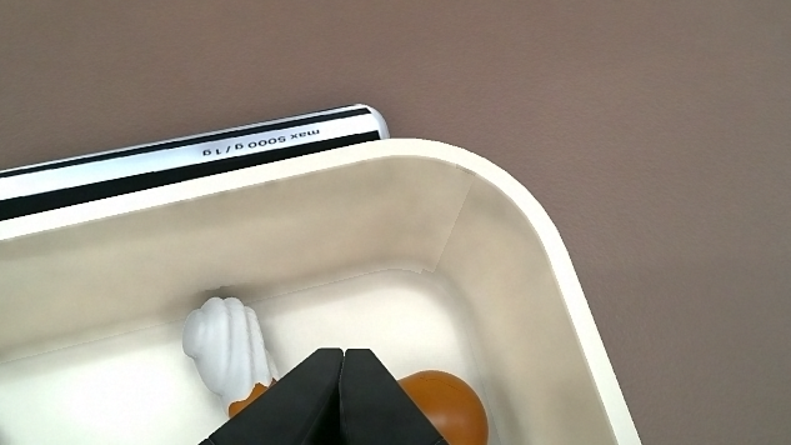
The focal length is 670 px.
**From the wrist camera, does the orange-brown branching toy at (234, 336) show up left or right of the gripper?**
left

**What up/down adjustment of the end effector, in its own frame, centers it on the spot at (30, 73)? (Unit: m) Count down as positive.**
-0.036

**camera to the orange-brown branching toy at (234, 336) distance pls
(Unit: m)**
0.166

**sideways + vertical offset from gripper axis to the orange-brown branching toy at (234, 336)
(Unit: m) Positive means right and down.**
(-0.031, 0.020)

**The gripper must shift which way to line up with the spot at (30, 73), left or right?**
left

